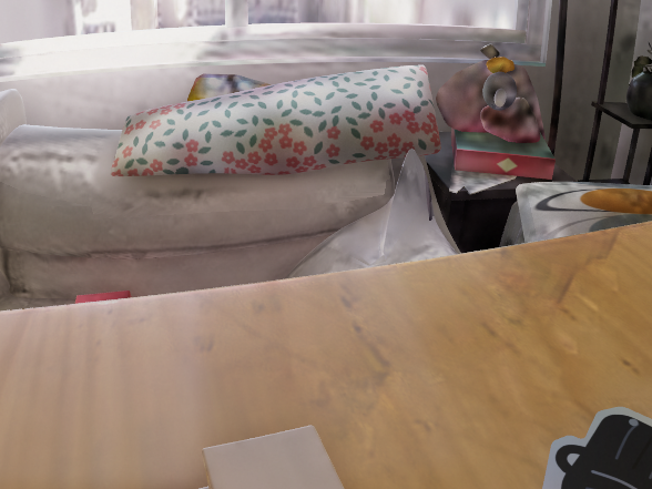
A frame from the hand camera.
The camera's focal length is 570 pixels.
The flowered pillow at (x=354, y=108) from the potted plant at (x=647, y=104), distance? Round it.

Around 0.93m, point to point.

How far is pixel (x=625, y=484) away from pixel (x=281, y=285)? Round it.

Straight line: 0.14m.

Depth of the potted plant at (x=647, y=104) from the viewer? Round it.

Maybe 1.45m.

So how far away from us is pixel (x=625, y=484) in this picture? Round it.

Estimated at 0.13m.

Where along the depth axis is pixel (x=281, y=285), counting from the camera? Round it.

I'd say 0.22m.

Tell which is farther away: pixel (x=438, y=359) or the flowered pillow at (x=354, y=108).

The flowered pillow at (x=354, y=108) is deeper.

